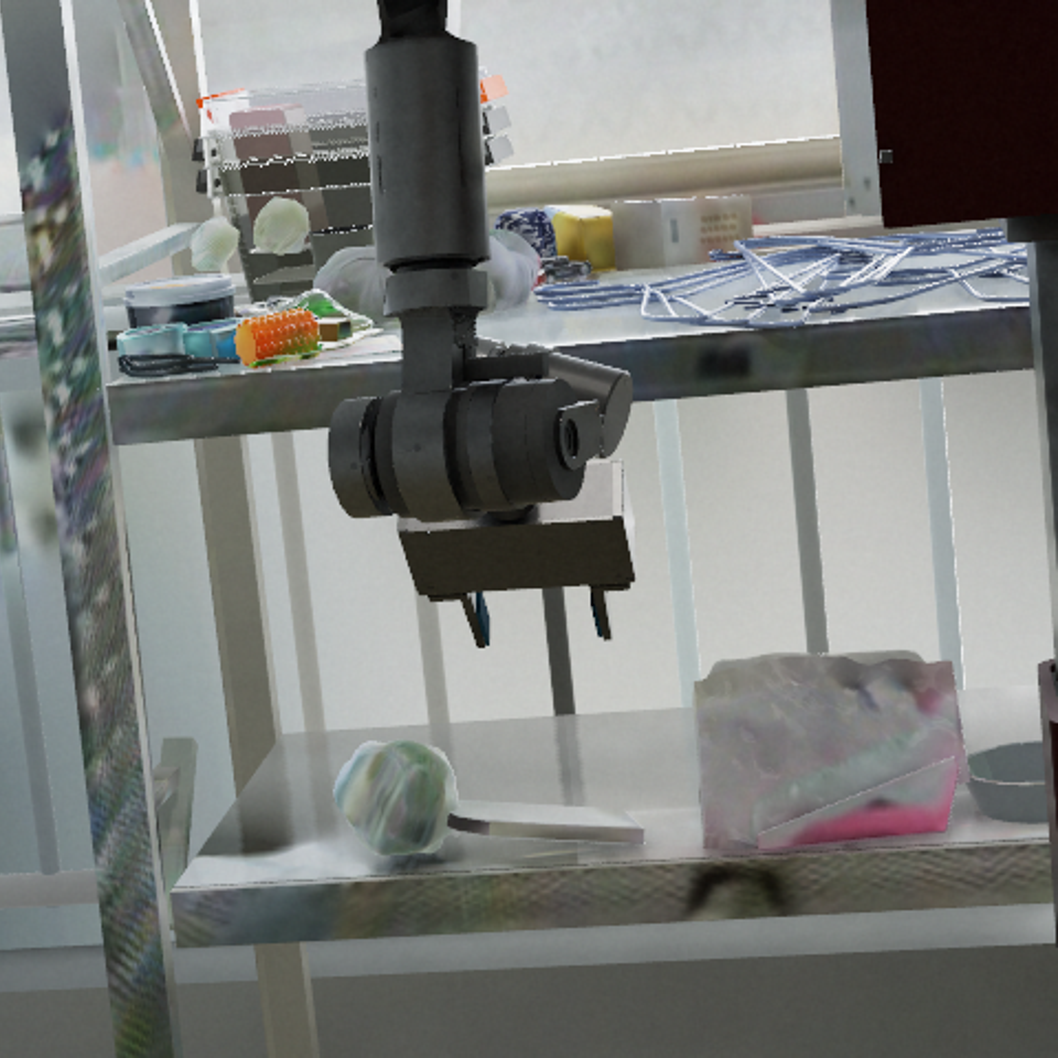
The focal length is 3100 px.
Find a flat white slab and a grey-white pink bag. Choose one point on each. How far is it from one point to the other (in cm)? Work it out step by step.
Flat white slab: at (519, 821), depth ≈ 252.2 cm
Grey-white pink bag: at (774, 741), depth ≈ 249.2 cm
Difference across the image ≈ 21.5 cm
Depth difference = 252.2 - 249.2 = 3.0 cm
Total distance = √(difference across the image² + depth difference²) = √(21.5² + 3.0²) = 21.7 cm
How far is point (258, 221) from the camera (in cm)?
274.7
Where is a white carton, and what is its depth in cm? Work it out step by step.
Position in the image: (653, 223)
Opposite edges: (680, 198), (684, 264)
Apparent size = √((684 - 680)² + (264 - 198)²) = 66 px
Physical size ≈ 6.1 cm
Distance from the camera = focal length · physical size / apparent size = 3100 · 6.1 / 66 = 286.5 cm
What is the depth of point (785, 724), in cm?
249.5
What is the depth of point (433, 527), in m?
1.962
